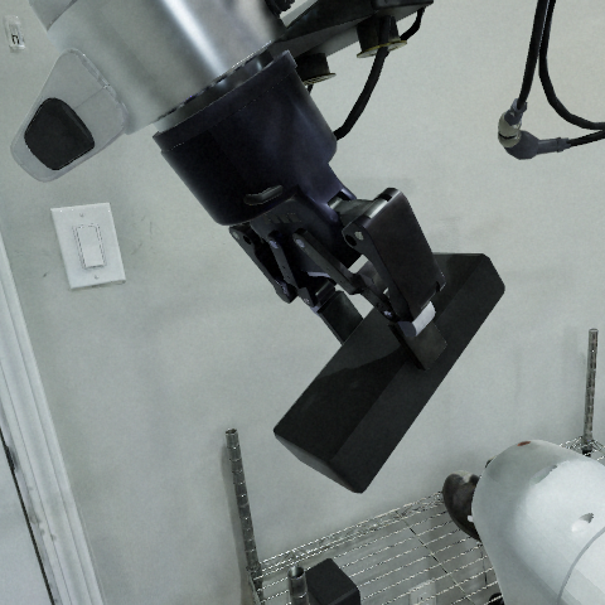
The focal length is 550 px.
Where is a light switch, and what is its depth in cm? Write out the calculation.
Location: (74, 270)
Opposite edges: (79, 205), (96, 284)
Size in the image = sqrt((96 - 79)^2 + (284 - 205)^2) = 81 px
Actual size: about 12.2 cm
Depth = focal length * actual size / size in the image = 550 * 12.2 / 81 = 82.8 cm
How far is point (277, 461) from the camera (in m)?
1.091
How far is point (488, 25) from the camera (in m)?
1.091
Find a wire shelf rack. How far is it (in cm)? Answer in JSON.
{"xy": [236, 460], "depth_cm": 99.2}
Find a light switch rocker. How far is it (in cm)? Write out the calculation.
Location: (92, 247)
Opposite edges: (85, 227), (94, 265)
Size in the image = sqrt((94 - 85)^2 + (265 - 227)^2) = 39 px
Actual size: about 5.9 cm
Depth = focal length * actual size / size in the image = 550 * 5.9 / 39 = 83.2 cm
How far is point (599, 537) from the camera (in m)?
0.318
